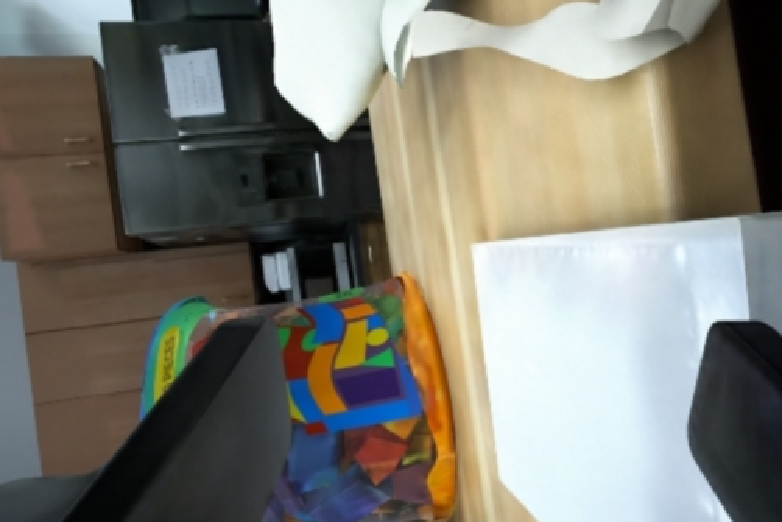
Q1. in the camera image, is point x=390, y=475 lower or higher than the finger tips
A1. Lower

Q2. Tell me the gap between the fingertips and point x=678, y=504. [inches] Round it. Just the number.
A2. 5

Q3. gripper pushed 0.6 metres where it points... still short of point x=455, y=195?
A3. No

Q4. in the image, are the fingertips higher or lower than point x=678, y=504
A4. Higher

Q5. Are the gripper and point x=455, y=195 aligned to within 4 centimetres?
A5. No

